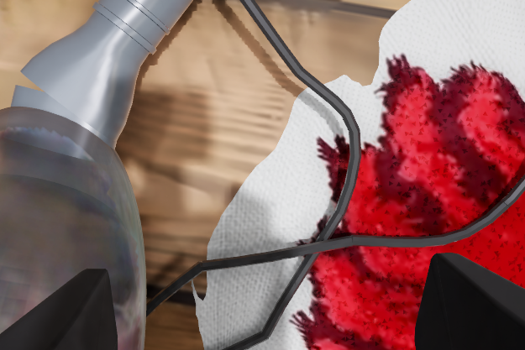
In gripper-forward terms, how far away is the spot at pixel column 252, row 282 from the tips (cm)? 20.3
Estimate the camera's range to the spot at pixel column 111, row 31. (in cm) 27.1
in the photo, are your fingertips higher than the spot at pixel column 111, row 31 no
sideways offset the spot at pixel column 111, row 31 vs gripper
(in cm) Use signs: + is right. -5.4
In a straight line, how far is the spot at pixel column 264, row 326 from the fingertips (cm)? 25.9
